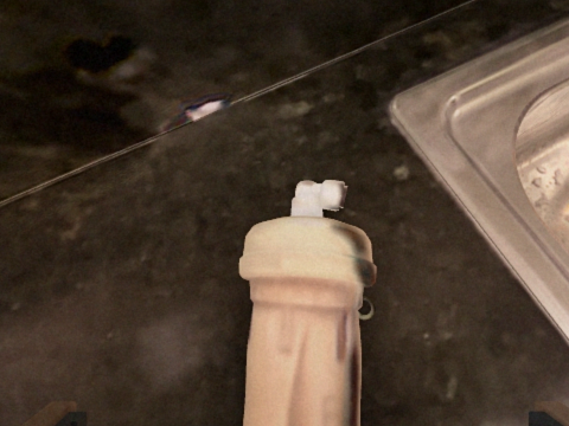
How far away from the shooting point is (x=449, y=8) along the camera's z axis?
0.247m

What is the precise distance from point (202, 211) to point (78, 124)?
8.2cm

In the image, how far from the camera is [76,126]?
165mm

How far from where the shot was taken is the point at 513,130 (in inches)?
8.48

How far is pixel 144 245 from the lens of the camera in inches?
7.07

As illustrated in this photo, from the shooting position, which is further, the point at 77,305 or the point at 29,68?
the point at 77,305

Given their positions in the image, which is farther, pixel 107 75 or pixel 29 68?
pixel 107 75

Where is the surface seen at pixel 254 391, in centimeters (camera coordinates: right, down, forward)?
(-1.2, 6.8, 11.7)

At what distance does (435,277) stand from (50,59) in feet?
0.725

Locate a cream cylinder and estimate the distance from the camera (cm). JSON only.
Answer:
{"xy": [314, 407], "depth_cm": 10.7}

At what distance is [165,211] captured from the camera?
18.7cm

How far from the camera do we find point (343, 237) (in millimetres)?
122

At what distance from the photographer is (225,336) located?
0.164m

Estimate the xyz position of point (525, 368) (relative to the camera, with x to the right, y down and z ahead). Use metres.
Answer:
(0.127, 0.082, 0.164)

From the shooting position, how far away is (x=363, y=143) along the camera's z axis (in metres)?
0.206

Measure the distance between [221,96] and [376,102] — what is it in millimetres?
108

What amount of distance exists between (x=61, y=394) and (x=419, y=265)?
0.204 m

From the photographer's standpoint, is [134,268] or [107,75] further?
[134,268]
